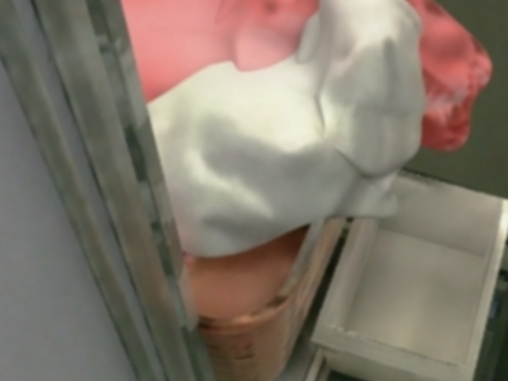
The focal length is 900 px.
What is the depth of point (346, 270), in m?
0.665
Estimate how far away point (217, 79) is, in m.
0.595
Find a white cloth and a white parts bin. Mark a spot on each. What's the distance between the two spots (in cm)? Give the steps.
White cloth: pixel (267, 137), depth ≈ 56.8 cm
White parts bin: pixel (419, 287), depth ≈ 74.0 cm
Offset in the image plane ≈ 16.9 cm
Depth offset = 74.0 − 56.8 = 17.2 cm
Total distance = √(offset in the image plane² + depth offset²) = √(16.9² + 17.2²) = 24.1 cm
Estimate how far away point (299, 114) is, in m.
0.585
